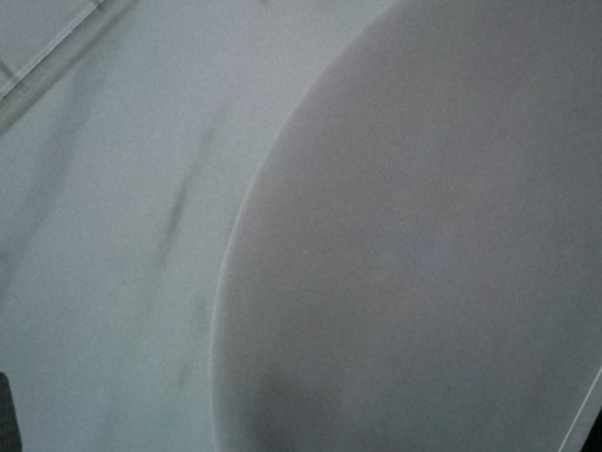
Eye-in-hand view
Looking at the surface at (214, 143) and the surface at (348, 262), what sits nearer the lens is the surface at (348, 262).
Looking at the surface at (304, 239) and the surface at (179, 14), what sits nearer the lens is the surface at (304, 239).
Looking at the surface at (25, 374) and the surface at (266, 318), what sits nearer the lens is the surface at (266, 318).
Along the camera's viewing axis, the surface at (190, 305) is 38.2cm out.
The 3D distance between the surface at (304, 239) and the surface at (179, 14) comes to 42.8cm.
